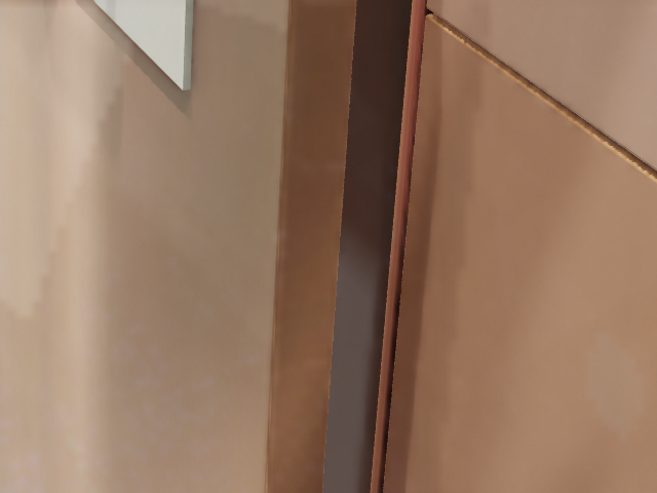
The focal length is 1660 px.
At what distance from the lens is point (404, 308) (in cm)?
46.1

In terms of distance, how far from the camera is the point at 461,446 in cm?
44.1

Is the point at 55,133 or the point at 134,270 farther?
the point at 55,133

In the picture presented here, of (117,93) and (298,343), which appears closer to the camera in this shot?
(298,343)

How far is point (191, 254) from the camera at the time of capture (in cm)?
52.2

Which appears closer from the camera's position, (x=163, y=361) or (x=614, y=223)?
(x=614, y=223)

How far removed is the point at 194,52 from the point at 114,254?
13.2 cm

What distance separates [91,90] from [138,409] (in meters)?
0.117

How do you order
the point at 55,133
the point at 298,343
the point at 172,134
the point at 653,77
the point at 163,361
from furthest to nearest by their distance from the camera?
1. the point at 55,133
2. the point at 163,361
3. the point at 172,134
4. the point at 298,343
5. the point at 653,77

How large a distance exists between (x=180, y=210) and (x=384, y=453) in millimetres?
103

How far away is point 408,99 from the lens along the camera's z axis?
0.441 meters

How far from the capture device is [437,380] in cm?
44.8

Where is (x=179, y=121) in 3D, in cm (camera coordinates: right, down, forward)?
(-4.6, -3.9, 51.4)

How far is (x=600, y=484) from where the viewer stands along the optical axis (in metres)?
0.379

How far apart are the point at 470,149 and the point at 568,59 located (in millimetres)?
53

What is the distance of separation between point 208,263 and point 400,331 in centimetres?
7.3

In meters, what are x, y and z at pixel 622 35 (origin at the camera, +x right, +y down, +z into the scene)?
(0.061, -0.044, 0.346)

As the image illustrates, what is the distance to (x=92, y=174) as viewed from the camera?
61.5 centimetres

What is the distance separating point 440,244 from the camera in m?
0.435

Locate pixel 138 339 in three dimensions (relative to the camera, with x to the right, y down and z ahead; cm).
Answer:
(-6.8, 3.3, 59.1)

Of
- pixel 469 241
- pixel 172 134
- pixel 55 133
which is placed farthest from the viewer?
pixel 55 133

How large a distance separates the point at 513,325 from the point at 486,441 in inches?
1.50

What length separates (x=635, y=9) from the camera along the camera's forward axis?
34.0cm
